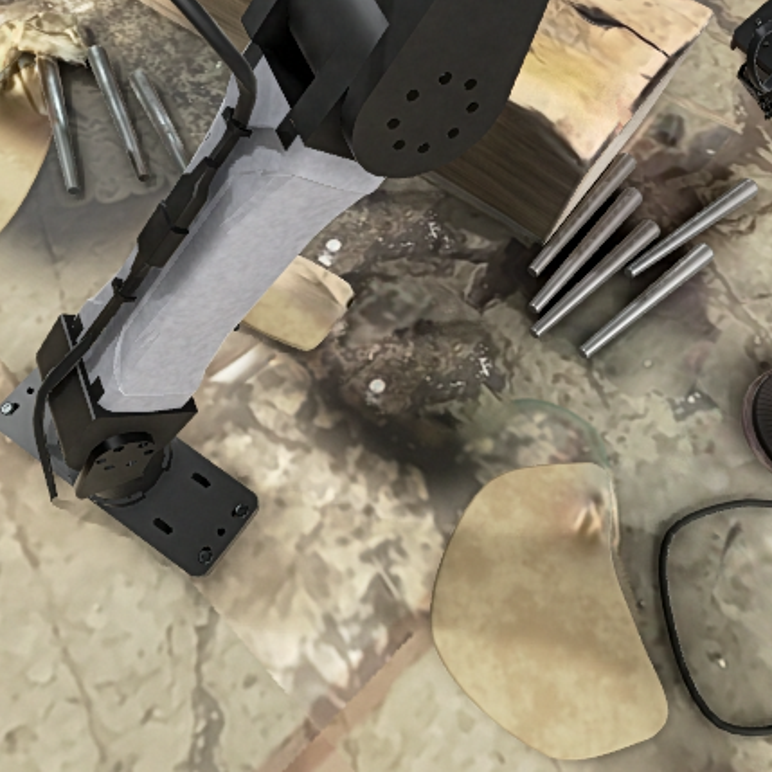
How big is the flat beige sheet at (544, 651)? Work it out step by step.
Real span ≈ 19.5 cm
Edges: (500, 474), (572, 759)
Span in pixels = √((572 - 500)² + (759 - 474)²) = 294 px
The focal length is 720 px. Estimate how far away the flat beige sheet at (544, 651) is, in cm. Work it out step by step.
Depth = focal length × real span / span in pixels = 720 × 19.5 / 294 = 47.8 cm
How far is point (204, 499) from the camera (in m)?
0.508
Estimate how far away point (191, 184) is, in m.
0.293
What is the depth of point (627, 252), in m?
0.615
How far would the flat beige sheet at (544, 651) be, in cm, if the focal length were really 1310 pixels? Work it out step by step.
Depth = focal length × real span / span in pixels = 1310 × 19.5 / 294 = 86.9 cm
